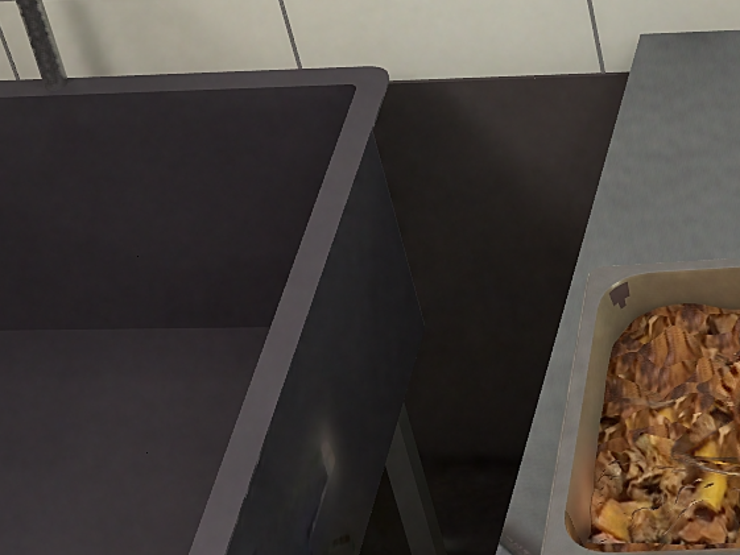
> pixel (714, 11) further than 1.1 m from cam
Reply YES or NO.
YES.
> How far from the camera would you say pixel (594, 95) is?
Pixel (594, 95) sits about 2.40 m away.
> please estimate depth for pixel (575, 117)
2.42 m.
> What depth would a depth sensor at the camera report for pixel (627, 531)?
I'd say 1.75 m.
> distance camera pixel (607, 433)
1.82 m from the camera.
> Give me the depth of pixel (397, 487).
Close to 2.66 m.
